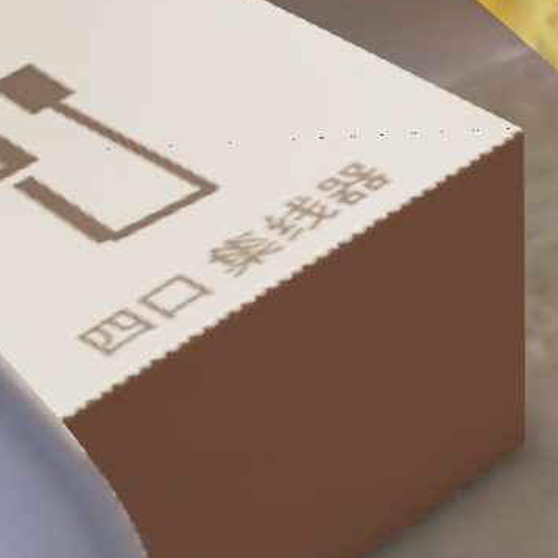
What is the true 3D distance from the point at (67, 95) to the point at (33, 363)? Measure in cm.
12.2
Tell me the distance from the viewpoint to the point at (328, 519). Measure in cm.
114.1
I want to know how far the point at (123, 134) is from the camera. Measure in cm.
113.9
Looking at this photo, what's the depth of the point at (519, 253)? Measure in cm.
115.6
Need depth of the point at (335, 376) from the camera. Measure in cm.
111.6
